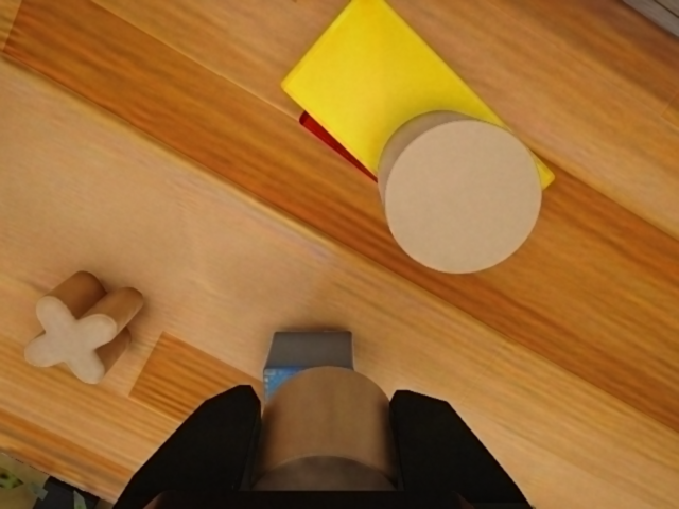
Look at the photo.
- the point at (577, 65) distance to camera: 0.180 meters
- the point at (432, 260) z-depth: 0.108 meters
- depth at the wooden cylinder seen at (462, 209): 0.105 meters
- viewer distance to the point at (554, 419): 0.217 meters
